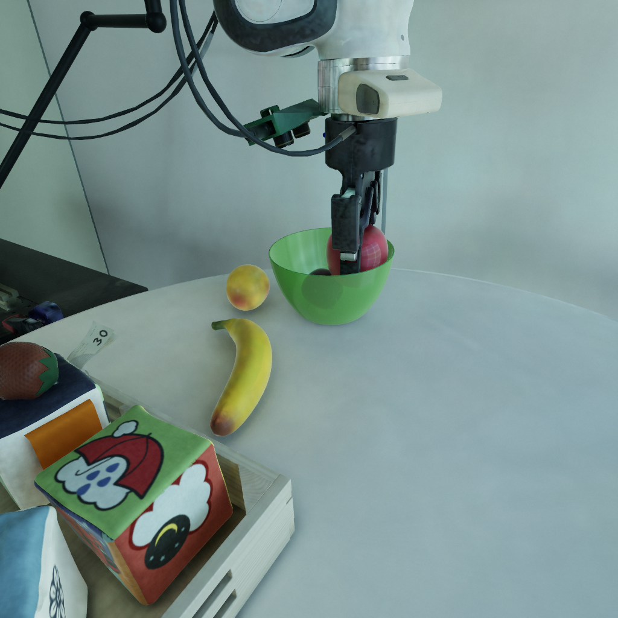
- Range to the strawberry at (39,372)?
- Seen from the camera, the strawberry at (39,372) lies at a depth of 31.6cm.
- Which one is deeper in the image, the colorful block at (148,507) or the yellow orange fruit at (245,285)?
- From the camera's viewpoint, the farther of the yellow orange fruit at (245,285) and the colorful block at (148,507) is the yellow orange fruit.
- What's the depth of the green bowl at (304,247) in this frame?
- The camera sees the green bowl at (304,247) at a depth of 61.2cm.
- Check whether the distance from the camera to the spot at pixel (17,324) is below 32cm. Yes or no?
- no
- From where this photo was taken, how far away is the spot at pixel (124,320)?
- The depth at the spot at pixel (124,320) is 58.8cm.
